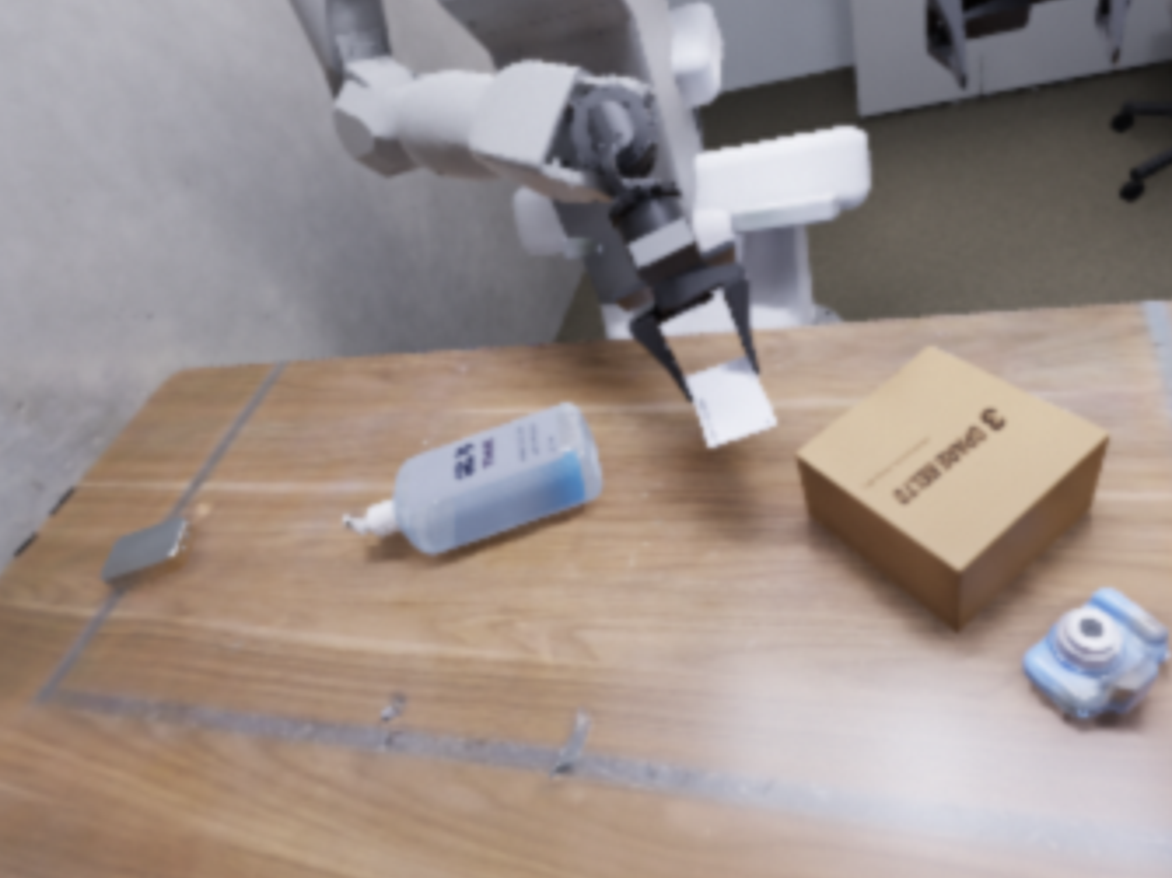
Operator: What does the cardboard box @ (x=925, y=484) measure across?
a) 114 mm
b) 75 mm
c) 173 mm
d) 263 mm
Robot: c
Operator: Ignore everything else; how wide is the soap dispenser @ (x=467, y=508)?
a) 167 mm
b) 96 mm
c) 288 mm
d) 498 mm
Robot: b
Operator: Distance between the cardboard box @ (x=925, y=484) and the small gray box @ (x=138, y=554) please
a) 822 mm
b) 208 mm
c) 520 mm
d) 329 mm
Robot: a
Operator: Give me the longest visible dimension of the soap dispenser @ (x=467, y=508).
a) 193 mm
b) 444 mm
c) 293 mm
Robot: a
